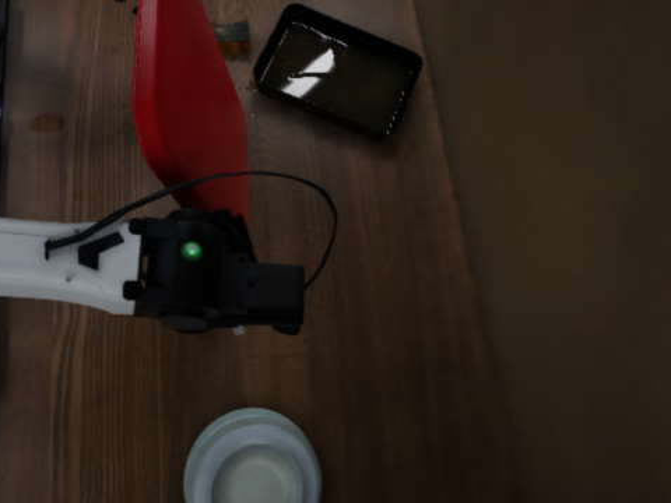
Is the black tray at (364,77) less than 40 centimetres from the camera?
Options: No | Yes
No
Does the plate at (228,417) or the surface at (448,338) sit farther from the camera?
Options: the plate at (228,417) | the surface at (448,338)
the surface at (448,338)
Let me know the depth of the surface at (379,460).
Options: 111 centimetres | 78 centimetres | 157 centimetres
78 centimetres
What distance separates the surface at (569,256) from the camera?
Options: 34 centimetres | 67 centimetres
67 centimetres
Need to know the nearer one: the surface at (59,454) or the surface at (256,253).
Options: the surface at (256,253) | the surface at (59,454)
the surface at (59,454)
